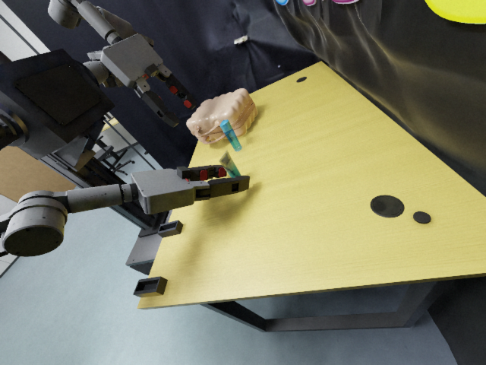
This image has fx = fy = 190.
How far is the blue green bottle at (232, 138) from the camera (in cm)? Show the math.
Physical size ~ 9.9 cm
Opposite edges: (228, 130), (238, 151)
Size in pixels = sqrt((238 - 228)**2 + (151 - 130)**2) = 23 px
Distance from the camera = focal length * physical size / size in pixels = 190 * 9.9 / 23 = 81.8 cm
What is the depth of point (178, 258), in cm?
53.7
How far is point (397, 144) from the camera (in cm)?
48.3
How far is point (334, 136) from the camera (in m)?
0.606
